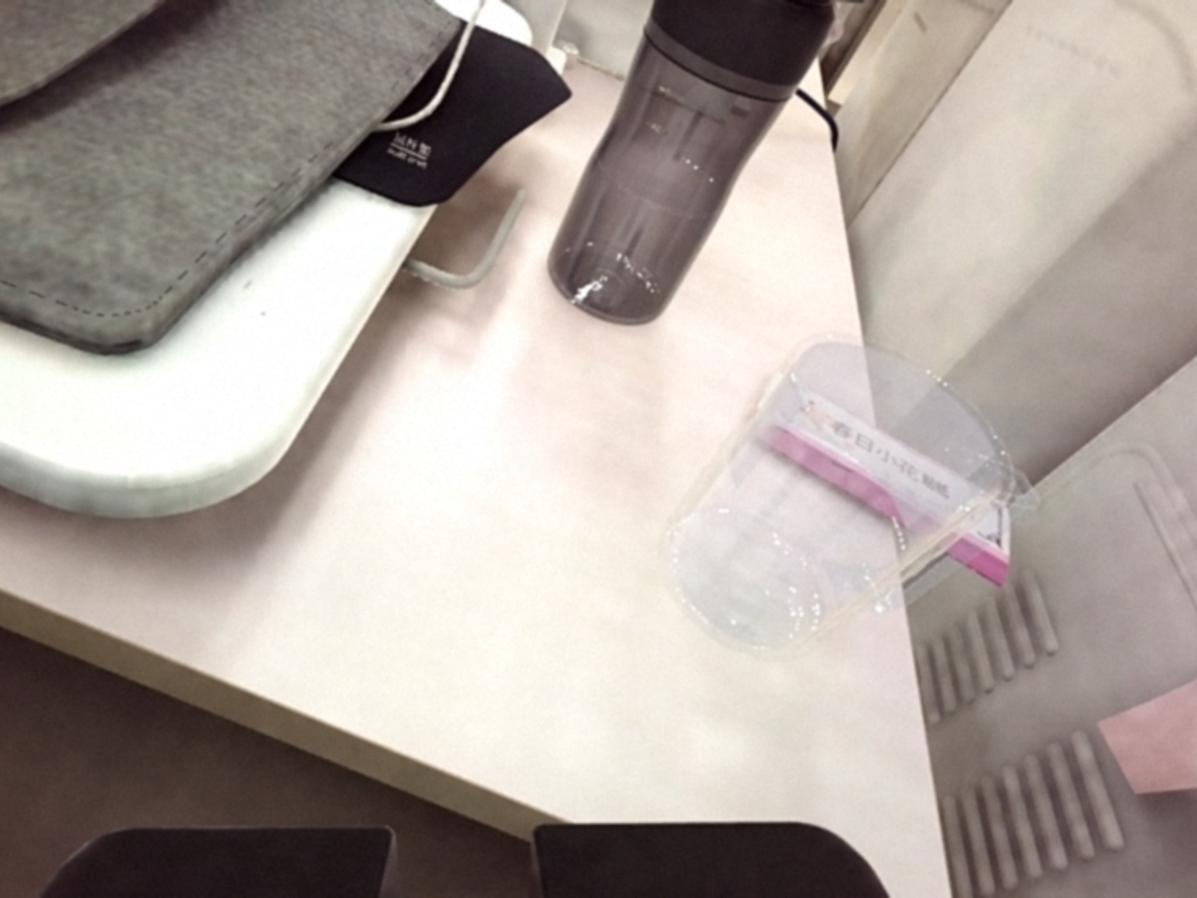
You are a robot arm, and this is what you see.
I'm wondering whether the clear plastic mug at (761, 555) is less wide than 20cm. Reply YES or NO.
YES.
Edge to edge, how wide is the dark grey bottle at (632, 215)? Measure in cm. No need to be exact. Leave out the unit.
7
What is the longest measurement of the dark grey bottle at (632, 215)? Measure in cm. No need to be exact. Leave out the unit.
13
